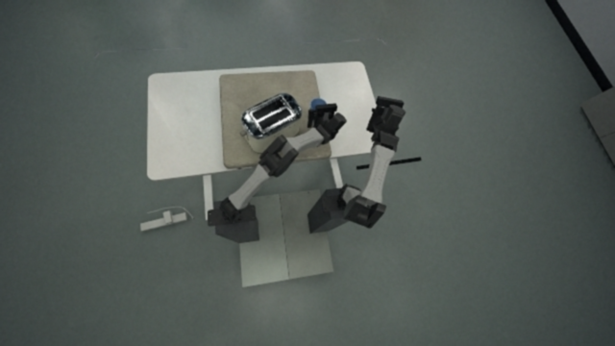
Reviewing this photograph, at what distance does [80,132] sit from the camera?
1896 mm

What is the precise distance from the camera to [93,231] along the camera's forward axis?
1.693 meters

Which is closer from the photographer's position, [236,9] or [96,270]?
[96,270]

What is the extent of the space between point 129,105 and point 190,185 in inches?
34.09

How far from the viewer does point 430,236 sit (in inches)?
77.72

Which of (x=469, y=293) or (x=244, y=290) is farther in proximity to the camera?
(x=469, y=293)

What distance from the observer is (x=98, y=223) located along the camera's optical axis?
171.2 cm

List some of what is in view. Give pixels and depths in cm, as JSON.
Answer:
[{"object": "white power strip", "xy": [149, 225], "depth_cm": 171.8}]

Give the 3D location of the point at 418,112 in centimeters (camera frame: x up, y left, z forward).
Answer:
(56.8, -104.9, 234.8)

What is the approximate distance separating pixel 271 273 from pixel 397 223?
1.041 metres

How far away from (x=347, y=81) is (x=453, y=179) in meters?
1.401

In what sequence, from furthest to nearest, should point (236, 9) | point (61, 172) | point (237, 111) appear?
point (236, 9), point (61, 172), point (237, 111)

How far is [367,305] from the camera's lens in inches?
69.19

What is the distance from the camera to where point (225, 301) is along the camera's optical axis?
165.7 centimetres

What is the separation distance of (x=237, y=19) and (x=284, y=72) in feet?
5.134

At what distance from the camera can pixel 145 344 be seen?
1530 millimetres

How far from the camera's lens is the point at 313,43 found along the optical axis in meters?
2.460

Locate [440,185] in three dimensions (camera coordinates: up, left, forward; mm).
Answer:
(-103, -1143, 2133)
